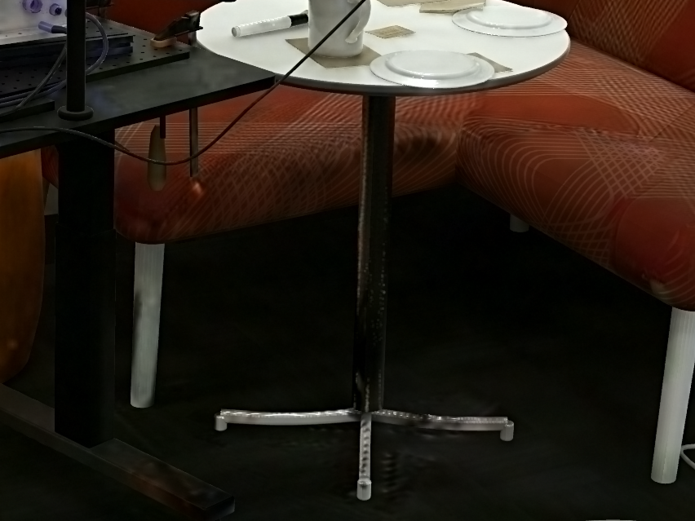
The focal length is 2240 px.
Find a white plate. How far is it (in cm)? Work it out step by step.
Pixel: (465, 66)
Edges: (370, 69), (494, 69)
Span in the image = 494 - 370 = 124 px
Actual span ≈ 18.8 cm
Distance = focal length · actual span / span in the image = 2240 · 18.8 / 124 = 339.6 cm
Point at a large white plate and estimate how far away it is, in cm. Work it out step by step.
Pixel: (547, 23)
Edges: (452, 17), (566, 24)
Span in the image = √((566 - 452)² + (24 - 17)²) = 114 px
Actual span ≈ 18.8 cm
Distance = focal length · actual span / span in the image = 2240 · 18.8 / 114 = 369.4 cm
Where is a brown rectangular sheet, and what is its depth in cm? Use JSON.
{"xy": [334, 64], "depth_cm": 338.8}
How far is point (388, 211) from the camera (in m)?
3.667
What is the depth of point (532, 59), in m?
3.470
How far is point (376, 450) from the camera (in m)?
3.742
